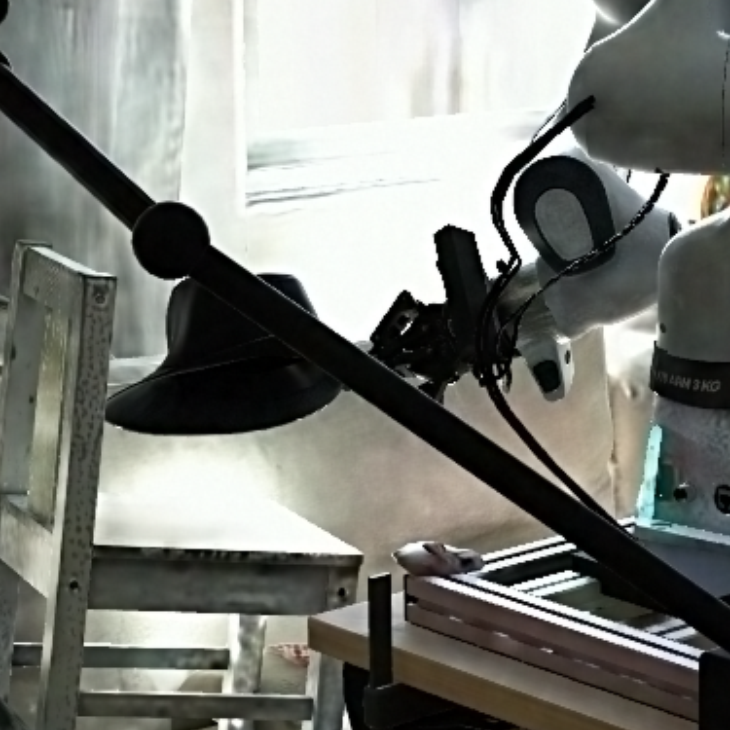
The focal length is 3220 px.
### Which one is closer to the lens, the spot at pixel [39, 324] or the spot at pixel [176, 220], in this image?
The spot at pixel [176, 220].

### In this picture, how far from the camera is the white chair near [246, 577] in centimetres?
~293 cm.

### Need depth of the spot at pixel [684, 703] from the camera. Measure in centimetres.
~228 cm.

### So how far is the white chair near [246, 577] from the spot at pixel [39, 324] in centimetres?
~33 cm.

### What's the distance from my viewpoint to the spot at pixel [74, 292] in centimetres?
~288 cm.

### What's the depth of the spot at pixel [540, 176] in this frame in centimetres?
~291 cm.

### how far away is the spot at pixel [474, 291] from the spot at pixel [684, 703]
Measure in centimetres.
~74 cm.

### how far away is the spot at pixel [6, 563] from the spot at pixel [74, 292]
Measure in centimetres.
~31 cm.

